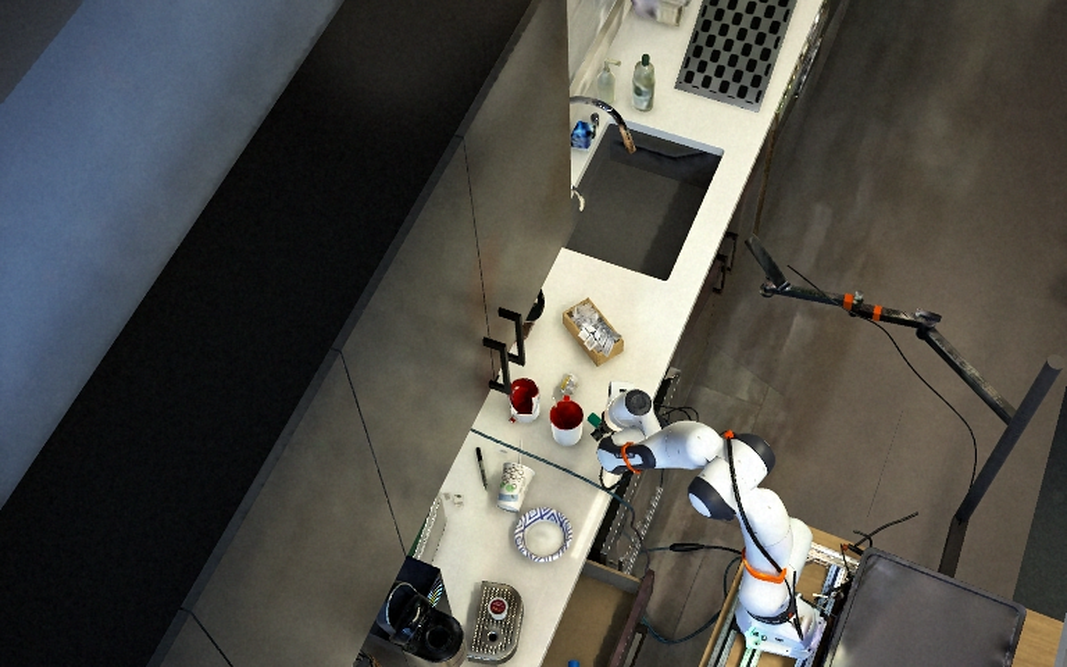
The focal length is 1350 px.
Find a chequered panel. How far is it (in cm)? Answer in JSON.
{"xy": [714, 64], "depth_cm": 436.2}
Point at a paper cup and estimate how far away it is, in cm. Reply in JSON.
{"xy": [520, 482], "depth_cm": 355.2}
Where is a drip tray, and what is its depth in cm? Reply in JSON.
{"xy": [493, 641], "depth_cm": 336.4}
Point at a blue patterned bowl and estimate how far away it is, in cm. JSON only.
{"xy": [531, 535], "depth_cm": 354.5}
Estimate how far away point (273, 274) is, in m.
2.227
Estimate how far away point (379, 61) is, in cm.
245.9
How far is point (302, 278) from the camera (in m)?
2.220
